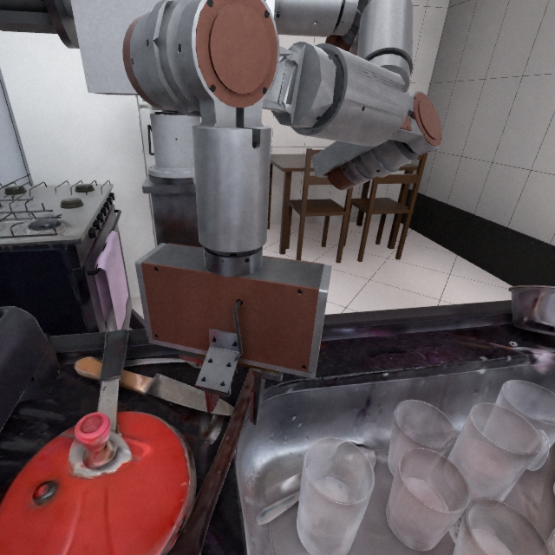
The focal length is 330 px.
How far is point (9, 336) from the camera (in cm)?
35.5
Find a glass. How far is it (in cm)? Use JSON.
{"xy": [421, 507], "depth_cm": 33.6}
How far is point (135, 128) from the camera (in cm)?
176.4
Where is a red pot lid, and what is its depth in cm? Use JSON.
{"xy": [95, 478], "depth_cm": 29.1}
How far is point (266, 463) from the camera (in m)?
0.459
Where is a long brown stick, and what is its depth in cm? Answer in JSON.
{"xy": [224, 458], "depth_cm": 32.5}
